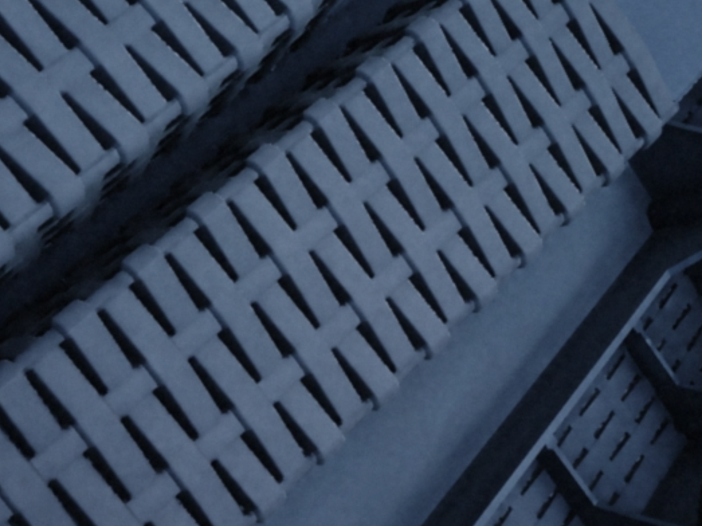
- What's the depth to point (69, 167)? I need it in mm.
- 220 millimeters.
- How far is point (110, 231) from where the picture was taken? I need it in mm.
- Point (110, 231) sits about 300 millimeters away.
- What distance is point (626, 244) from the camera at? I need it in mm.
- About 411 millimeters from the camera.
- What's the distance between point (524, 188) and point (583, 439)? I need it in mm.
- 126 millimeters or so.
